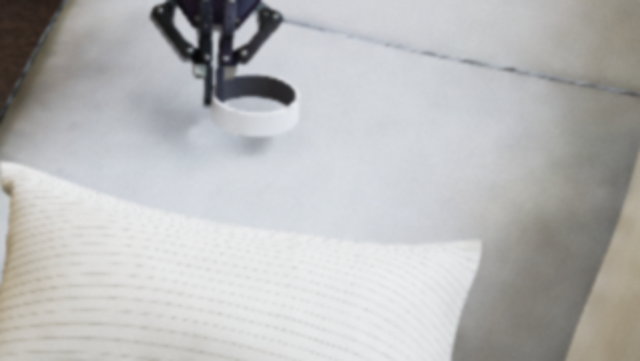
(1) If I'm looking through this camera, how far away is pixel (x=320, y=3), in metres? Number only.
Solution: 4.39
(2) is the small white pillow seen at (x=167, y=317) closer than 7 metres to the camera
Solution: yes
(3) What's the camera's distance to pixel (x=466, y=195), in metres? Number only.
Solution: 4.07
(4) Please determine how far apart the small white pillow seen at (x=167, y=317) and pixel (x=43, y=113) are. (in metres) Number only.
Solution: 0.59
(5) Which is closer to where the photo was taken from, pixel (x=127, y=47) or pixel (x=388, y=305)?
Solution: pixel (x=388, y=305)
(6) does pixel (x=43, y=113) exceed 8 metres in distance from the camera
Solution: no
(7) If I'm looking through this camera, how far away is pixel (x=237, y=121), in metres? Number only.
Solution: 4.08
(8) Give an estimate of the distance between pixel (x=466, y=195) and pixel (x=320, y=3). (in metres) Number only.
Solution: 0.40
